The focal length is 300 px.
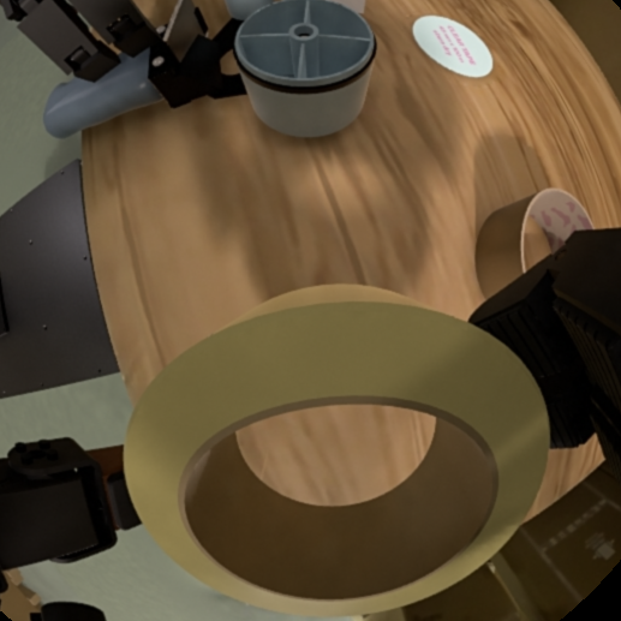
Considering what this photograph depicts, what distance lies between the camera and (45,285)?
0.524m

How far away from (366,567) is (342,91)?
0.647 feet

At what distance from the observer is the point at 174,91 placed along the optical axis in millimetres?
142

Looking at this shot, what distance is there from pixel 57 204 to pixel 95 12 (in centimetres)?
68.5

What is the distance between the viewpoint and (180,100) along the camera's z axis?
0.153 metres

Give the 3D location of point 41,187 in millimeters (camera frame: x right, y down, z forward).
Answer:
(-701, -306, 503)

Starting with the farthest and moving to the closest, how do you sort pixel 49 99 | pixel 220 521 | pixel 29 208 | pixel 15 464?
pixel 29 208, pixel 49 99, pixel 220 521, pixel 15 464

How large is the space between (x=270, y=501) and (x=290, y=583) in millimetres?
38

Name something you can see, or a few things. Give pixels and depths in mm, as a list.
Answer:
- yellow tape roll (384, 544): 83 mm

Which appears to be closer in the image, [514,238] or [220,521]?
[220,521]

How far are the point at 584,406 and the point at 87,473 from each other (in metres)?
0.151

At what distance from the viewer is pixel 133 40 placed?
98mm

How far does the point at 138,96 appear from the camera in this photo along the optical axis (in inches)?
5.31

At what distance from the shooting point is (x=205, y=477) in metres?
0.075

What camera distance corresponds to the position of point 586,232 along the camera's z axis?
0.045m

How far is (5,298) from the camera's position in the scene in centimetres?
52.2

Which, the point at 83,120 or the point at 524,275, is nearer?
the point at 524,275

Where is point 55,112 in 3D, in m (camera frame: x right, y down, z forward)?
(-0.185, -0.142, 0.125)
